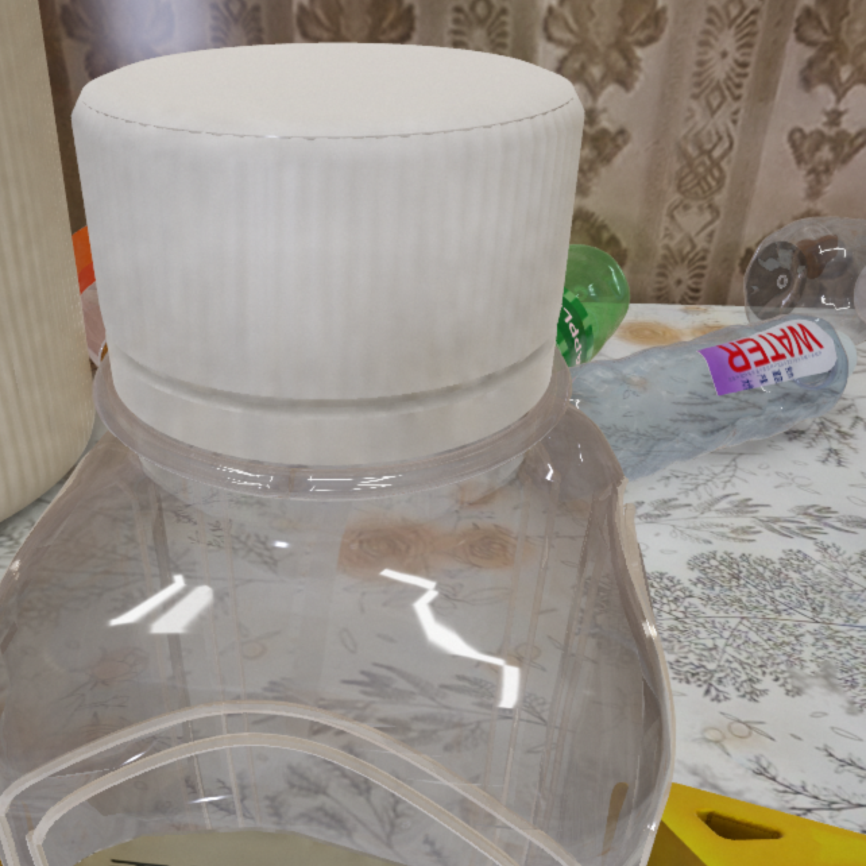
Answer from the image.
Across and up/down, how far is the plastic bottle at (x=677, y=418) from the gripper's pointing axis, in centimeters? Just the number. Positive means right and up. (14.9, -6.1)
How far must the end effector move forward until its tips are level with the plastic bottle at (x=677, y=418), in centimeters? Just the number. 28.0
